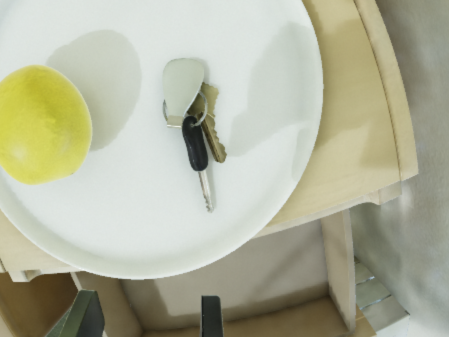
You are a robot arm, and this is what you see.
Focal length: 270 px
Distance between end-effector fingertips and the yellow fruit, in metres? -> 0.094 metres.
Looking at the image, how far left or right of the fingertips is the keys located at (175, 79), in metres? -> 0.008 metres right.
You're looking through the wrist camera. How would you move to aim straight at point (62, 141), in metres? -> 0.049 metres left, then 0.055 metres up.
How much up-down offset separates the keys from the TCP's approach line in the tool frame, in metres? -> 0.084 metres up.
how far is point (84, 184) in front of gripper along the direction its pointing
Report lengths in metres. -> 0.094 metres.
I need the approach-axis distance from the fingertips to point (62, 141). Report lengths in metres. -> 0.051 metres.
distance left right from fingers to point (75, 238), in metres? -> 0.069 metres left.
